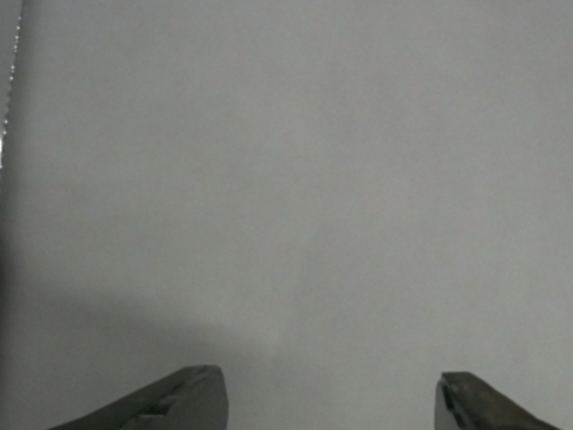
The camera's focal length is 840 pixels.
**Question:** Pick the farther one: the spot at pixel (x=486, y=414) or the spot at pixel (x=275, y=343).
1: the spot at pixel (x=486, y=414)
2: the spot at pixel (x=275, y=343)
**Answer:** 2

**Question:** how far is the spot at pixel (x=319, y=108) from the spot at pixel (x=275, y=343) in real life
1: 1.4 inches
2: 2.5 inches
**Answer:** 2

**Question:** depth of the spot at pixel (x=136, y=110)
1: 3.0 inches
2: 1.7 inches
3: 5.2 inches
4: 9.2 inches
**Answer:** 4

